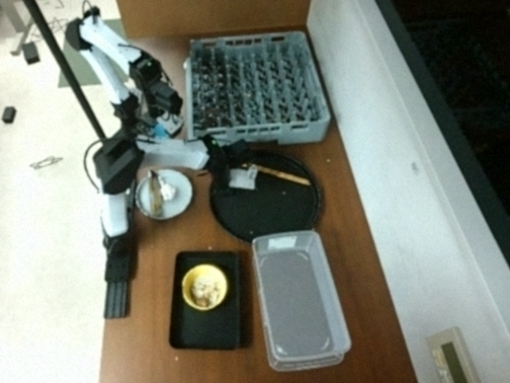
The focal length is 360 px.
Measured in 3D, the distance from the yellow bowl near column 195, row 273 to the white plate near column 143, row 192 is 35 cm.
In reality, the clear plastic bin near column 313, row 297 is 19 cm wide.
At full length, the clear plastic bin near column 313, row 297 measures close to 33 cm.
